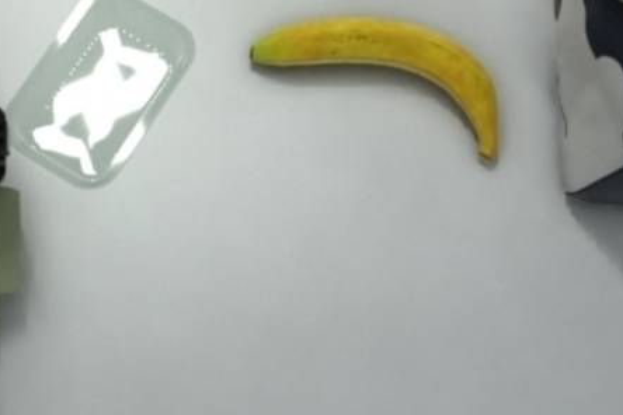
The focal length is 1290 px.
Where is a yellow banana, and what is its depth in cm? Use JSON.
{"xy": [394, 44], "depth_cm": 98.2}
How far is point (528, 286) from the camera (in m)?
0.946
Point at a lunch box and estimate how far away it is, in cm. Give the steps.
Position in the image: (82, 83)
Edges: (44, 168), (151, 7)
Span in pixels = √((151 − 44)² + (168 − 7)²) = 193 px
True span ≈ 15.0 cm
Depth = focal length × true span ÷ span in pixels = 1290 × 15.0 ÷ 193 = 100.3 cm
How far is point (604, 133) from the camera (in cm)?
90.3
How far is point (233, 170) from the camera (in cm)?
98.2
